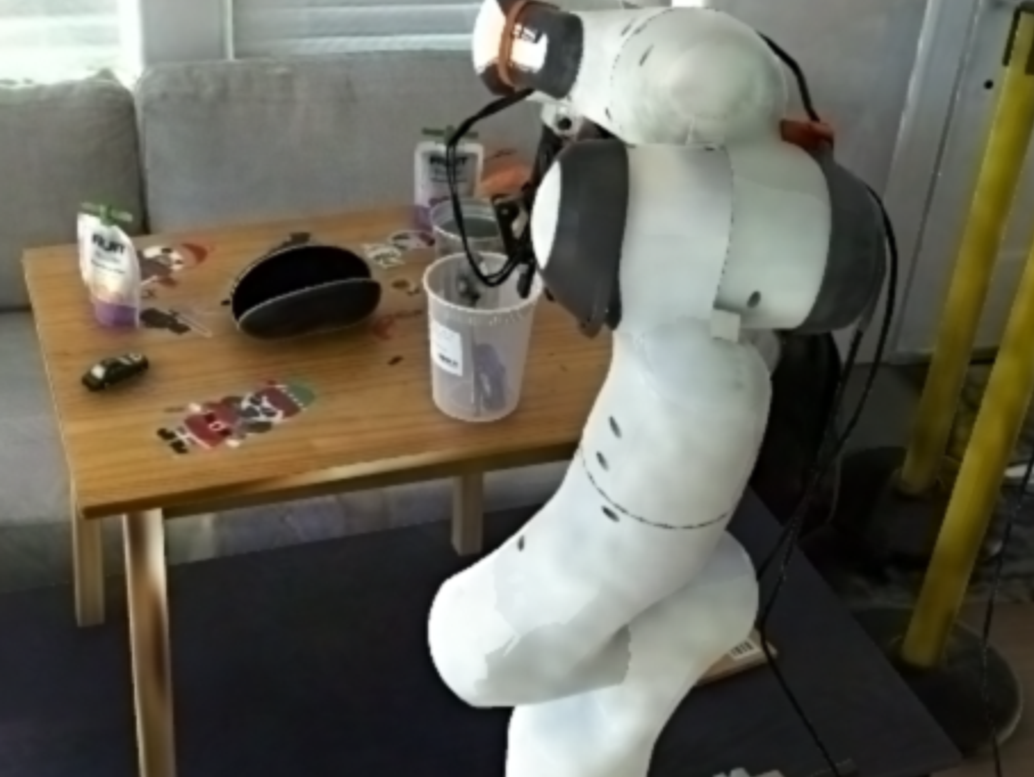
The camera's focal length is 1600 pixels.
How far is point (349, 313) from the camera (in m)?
1.704
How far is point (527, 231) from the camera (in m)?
1.366
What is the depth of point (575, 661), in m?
1.115
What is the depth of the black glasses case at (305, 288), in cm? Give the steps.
Real size ≈ 16.9 cm
Edges: (222, 305), (371, 276)
Size in pixels = √((371 - 222)² + (305 - 276)²) = 152 px
Depth = focal length · real size / size in pixels = 1600 · 16.9 / 152 = 177.9 cm
